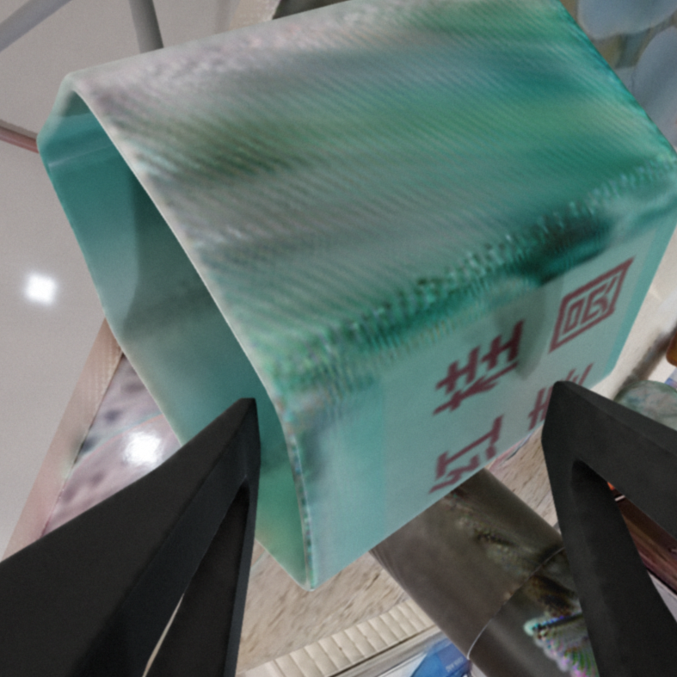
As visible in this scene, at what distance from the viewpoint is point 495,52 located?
107 mm

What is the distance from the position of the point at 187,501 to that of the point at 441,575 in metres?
0.239

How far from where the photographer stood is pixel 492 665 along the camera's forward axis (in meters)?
0.260

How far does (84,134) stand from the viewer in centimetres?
12.9

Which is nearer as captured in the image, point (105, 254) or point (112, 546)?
point (112, 546)

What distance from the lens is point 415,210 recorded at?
0.089 m

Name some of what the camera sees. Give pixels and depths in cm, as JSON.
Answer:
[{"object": "teal hexagonal tub", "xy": [483, 165], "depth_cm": 9.6}]

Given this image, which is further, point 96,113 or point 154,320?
point 154,320

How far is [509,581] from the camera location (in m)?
0.260

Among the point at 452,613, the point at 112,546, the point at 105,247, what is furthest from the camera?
the point at 452,613

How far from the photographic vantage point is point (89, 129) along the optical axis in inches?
4.99

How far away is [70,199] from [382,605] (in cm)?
41.6

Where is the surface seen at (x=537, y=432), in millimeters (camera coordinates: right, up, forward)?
(159, -75, 470)

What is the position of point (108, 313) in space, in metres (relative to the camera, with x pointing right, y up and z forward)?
(-0.062, 0.007, 0.160)

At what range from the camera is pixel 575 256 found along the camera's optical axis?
0.099 meters

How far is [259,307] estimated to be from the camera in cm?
7.6

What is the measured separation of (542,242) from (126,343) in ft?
0.379

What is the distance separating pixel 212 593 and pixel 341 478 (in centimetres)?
2.6
